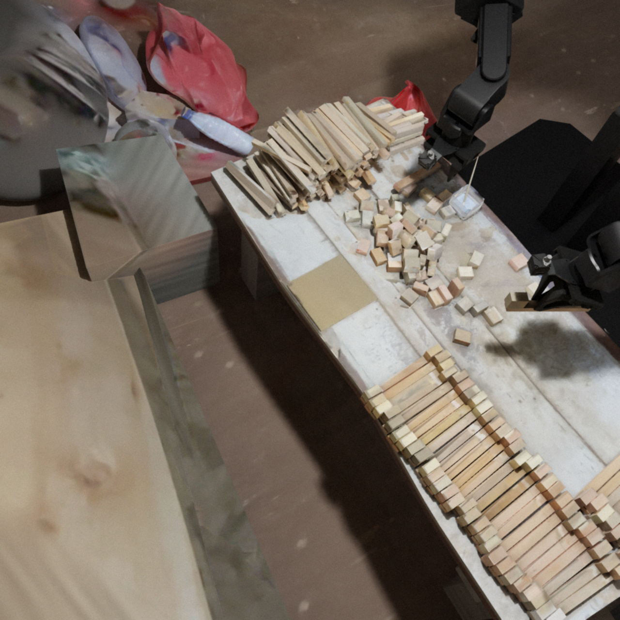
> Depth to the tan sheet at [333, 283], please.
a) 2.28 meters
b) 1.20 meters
b)
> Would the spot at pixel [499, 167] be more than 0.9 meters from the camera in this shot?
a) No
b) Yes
b)
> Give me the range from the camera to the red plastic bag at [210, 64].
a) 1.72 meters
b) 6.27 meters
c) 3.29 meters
a)
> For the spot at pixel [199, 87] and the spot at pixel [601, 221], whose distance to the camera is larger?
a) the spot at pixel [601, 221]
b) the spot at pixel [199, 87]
b)
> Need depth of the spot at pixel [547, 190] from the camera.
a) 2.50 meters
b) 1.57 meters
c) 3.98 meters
b)
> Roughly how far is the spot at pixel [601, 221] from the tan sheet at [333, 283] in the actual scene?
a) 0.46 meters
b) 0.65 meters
b)
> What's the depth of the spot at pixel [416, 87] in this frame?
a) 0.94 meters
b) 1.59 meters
b)
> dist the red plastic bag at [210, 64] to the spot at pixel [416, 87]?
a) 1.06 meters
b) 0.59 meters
b)
